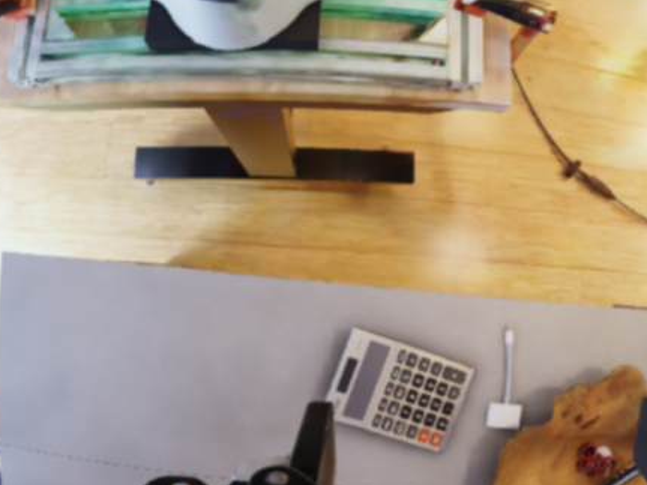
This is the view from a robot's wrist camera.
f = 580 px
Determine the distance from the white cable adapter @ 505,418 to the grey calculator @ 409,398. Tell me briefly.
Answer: approx 0.114 m
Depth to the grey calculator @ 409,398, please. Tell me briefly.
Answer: Roughly 0.582 m from the viewpoint.
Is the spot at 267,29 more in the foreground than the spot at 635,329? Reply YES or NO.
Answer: YES
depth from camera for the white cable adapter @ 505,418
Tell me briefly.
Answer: Around 0.592 m.
